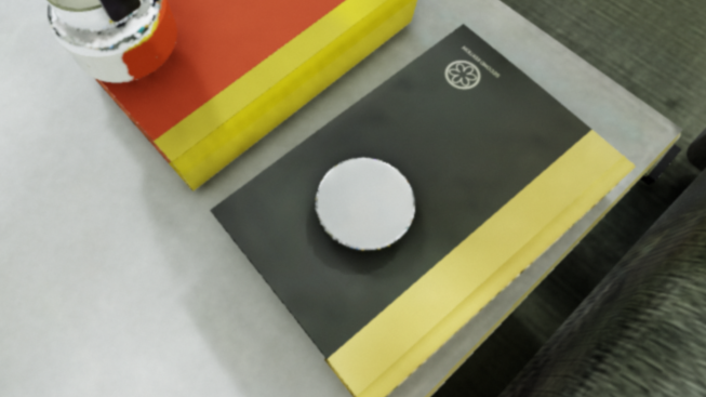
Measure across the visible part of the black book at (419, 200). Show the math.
True span ≈ 15.9 cm
Opposite edges: (339, 113), (501, 290)
Span in pixels = sqrt((501 - 339)^2 + (290 - 113)^2) = 240 px
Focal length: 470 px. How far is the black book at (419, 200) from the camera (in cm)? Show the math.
Distance = focal length * true span / span in pixels = 470 * 15.9 / 240 = 31.1 cm
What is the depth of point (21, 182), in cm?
37.9
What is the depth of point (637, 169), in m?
0.359
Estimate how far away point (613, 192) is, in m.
0.353
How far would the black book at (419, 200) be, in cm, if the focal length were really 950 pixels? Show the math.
Distance = focal length * true span / span in pixels = 950 * 15.9 / 240 = 62.9 cm
